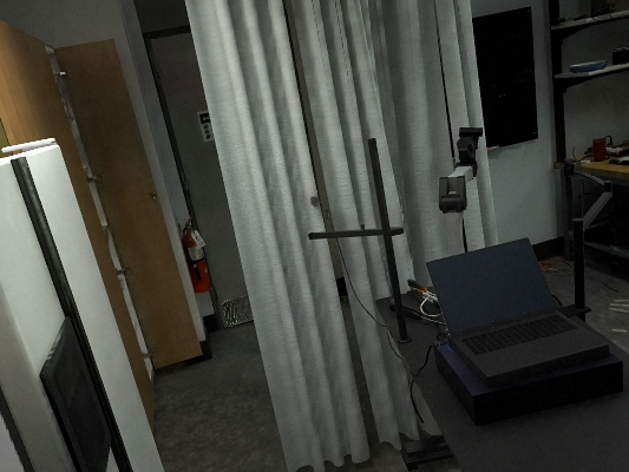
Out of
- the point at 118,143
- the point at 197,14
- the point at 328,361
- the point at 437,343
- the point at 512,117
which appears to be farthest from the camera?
the point at 512,117

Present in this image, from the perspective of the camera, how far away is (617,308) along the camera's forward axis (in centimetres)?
329.5

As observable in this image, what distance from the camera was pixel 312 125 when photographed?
377.2 centimetres

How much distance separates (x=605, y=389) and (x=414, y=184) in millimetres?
1223

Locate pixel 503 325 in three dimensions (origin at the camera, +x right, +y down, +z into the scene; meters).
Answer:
(0.558, 0.264, 1.546)

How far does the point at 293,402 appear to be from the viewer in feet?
7.644

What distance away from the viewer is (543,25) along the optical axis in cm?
365.4

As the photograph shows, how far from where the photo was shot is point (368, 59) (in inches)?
82.29

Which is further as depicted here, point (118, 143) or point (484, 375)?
point (118, 143)

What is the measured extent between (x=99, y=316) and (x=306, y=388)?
100.2cm

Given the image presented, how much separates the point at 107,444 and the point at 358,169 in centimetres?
139.1

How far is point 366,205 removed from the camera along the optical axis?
2.199m

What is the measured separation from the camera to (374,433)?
258.2 cm

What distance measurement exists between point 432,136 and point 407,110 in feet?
0.565

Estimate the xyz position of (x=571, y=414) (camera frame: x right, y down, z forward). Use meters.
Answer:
(0.652, 0.453, 1.330)

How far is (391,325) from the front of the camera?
1.957 metres

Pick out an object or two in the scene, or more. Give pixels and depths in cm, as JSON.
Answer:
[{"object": "fire extinguisher", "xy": [191, 244], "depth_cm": 348.6}, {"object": "open wooden door", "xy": [119, 188], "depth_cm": 303.5}, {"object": "black box", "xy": [473, 400], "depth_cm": 132.8}, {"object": "laptop", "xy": [521, 323], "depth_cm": 153.4}]

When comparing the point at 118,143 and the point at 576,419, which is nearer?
the point at 576,419
